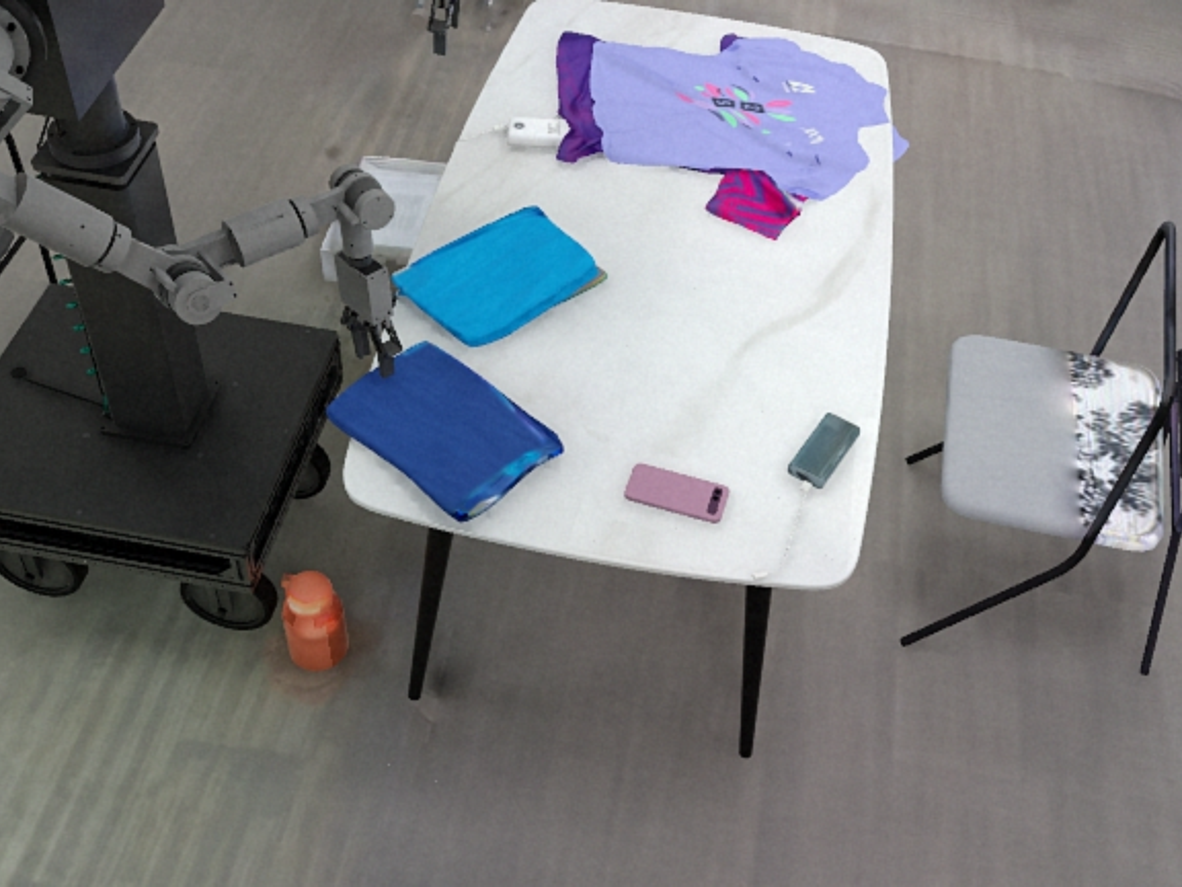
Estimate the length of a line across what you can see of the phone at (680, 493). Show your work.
Actual size ≈ 16.2 cm
Opposite edges: (628, 479), (726, 506)
Size in pixels = √((726 − 628)² + (506 − 479)²) = 102 px
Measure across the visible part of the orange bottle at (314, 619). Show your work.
Actual size ≈ 11.5 cm
Opposite edges: (283, 625), (344, 615)
Size in pixels = √((344 − 283)² + (625 − 615)²) = 62 px
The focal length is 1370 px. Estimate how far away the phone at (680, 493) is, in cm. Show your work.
Distance from the camera = focal length × actual size / size in pixels = 1370 × 16.2 / 102 = 217.6 cm
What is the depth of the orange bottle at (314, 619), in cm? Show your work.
Distance from the camera = focal length × actual size / size in pixels = 1370 × 11.5 / 62 = 254.1 cm
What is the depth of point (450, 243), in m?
2.51
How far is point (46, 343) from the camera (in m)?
2.70
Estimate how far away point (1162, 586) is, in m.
2.68
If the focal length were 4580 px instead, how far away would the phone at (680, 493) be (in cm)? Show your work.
Distance from the camera = focal length × actual size / size in pixels = 4580 × 16.2 / 102 = 727.4 cm
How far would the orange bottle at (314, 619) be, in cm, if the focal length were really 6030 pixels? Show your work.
Distance from the camera = focal length × actual size / size in pixels = 6030 × 11.5 / 62 = 1118.5 cm
